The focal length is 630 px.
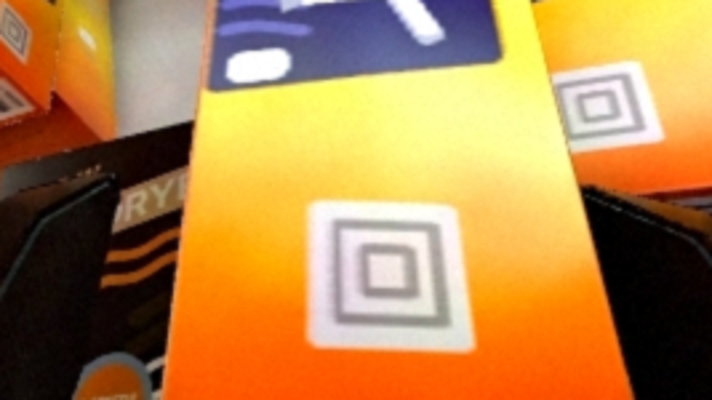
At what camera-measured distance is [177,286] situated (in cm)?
7.7

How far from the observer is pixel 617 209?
0.096m

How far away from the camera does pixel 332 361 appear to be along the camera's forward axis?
2.93 inches

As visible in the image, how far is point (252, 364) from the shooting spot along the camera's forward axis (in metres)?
0.073

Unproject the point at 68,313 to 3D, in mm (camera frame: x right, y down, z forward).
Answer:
(-39, 15, 79)

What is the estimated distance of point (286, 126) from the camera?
0.299 ft

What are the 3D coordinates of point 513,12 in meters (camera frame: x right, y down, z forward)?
(0.025, -0.031, 0.109)

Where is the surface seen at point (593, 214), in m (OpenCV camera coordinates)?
(0.035, 0.002, 0.102)

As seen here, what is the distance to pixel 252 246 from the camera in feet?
0.264

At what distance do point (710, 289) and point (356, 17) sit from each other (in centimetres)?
6.3

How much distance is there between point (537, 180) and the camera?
9.2 centimetres

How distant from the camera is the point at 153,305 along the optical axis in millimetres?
200

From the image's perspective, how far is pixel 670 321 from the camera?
0.083 meters
